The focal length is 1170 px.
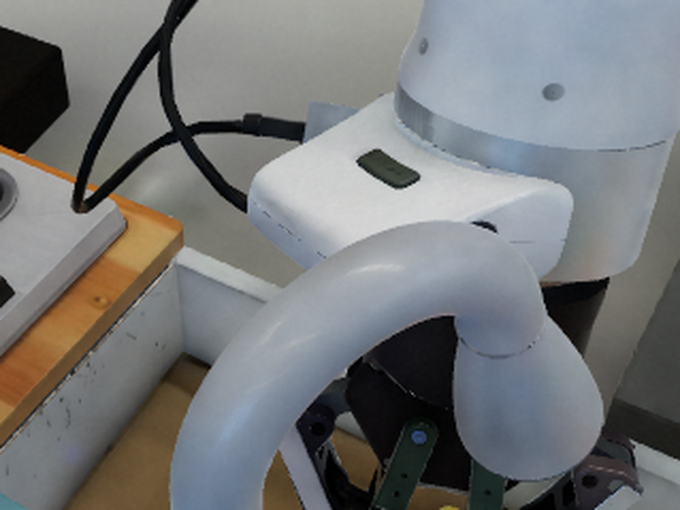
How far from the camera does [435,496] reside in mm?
542

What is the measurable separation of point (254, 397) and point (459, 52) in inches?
6.11

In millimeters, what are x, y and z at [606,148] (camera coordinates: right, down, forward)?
(74, -30, 340)

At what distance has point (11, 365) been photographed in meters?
0.483

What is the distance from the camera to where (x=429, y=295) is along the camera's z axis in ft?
0.761

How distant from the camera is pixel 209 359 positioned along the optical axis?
58.6cm

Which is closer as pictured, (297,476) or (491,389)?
(491,389)

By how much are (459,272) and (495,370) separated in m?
0.048

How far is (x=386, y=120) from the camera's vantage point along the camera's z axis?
371 millimetres

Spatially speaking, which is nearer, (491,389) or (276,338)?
(276,338)

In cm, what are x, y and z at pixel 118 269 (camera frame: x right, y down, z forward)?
(-10.1, 0.7, 52.6)

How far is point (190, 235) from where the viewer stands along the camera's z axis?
135.6 cm

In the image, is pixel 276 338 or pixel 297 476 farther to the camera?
pixel 297 476

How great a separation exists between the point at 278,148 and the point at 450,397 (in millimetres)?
1105

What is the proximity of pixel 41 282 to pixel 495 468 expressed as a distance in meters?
0.260

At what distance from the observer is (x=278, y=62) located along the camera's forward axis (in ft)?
5.260

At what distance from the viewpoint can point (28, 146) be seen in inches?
56.97
